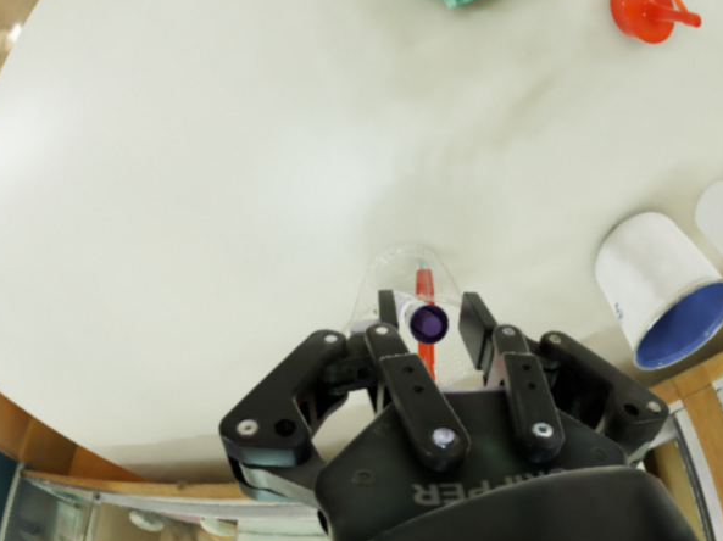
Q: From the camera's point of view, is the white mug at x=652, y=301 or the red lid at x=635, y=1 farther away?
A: the white mug
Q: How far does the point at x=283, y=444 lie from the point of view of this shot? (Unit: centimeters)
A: The depth is 7.4 cm.
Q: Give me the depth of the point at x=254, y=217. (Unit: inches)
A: About 9.2 in.
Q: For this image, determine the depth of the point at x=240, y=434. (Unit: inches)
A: It's about 3.0 in away.
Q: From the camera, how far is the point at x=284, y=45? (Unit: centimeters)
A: Looks like 16.1 cm.
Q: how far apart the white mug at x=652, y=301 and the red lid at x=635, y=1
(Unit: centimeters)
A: It comes to 18.3 cm.
